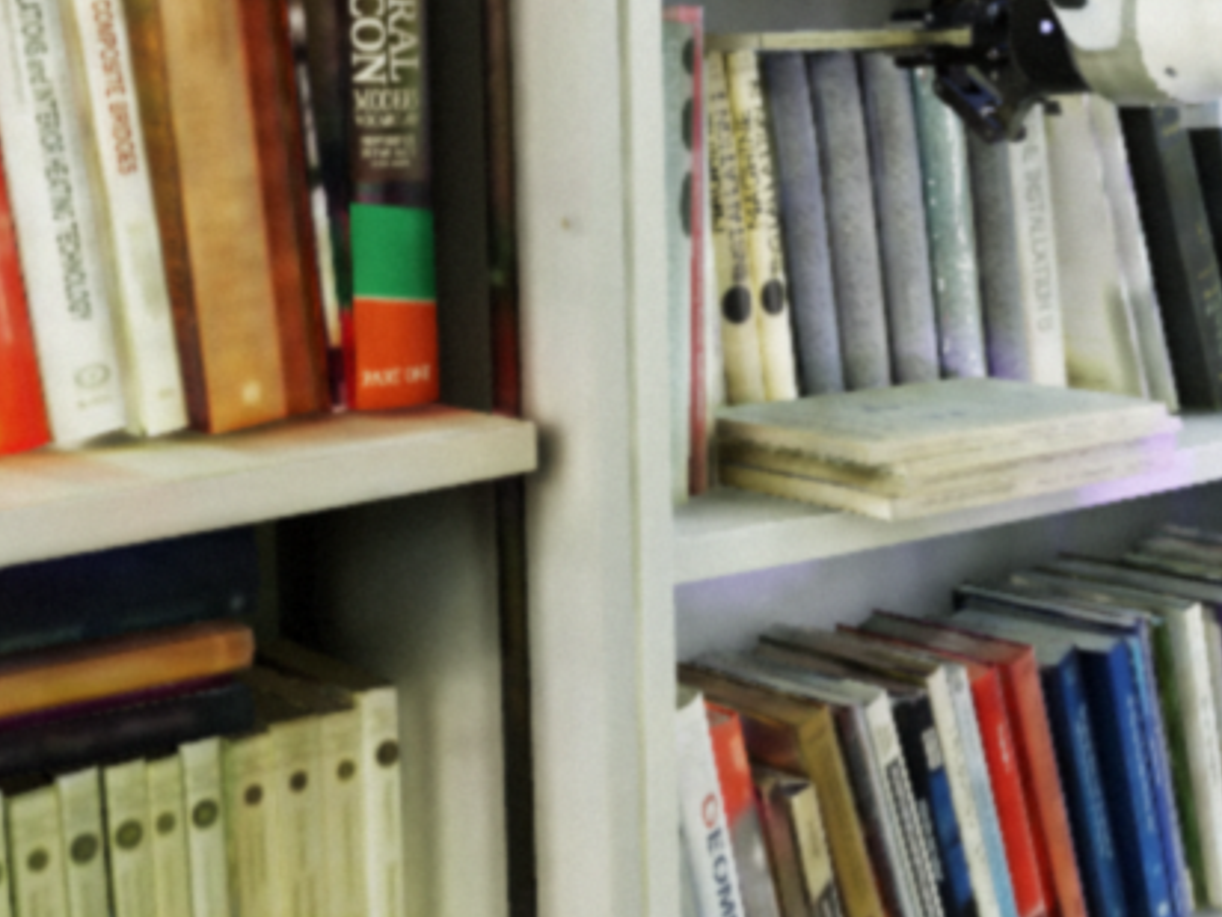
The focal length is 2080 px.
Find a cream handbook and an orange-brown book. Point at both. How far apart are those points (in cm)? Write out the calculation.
Cream handbook: at (123, 146), depth ~ 100.1 cm
Orange-brown book: at (232, 301), depth ~ 102.1 cm
Difference in the image plane ~ 8.9 cm
Depth difference = 102.1 - 100.1 = 2.0 cm
Total distance = sqrt(difference in the image plane**2 + depth difference**2) = sqrt(8.9**2 + 2.0**2) = 9.1 cm
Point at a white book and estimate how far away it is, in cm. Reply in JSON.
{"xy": [69, 262], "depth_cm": 100.2}
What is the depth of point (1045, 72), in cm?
111.9
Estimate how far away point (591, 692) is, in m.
1.01
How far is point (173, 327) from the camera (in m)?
1.02
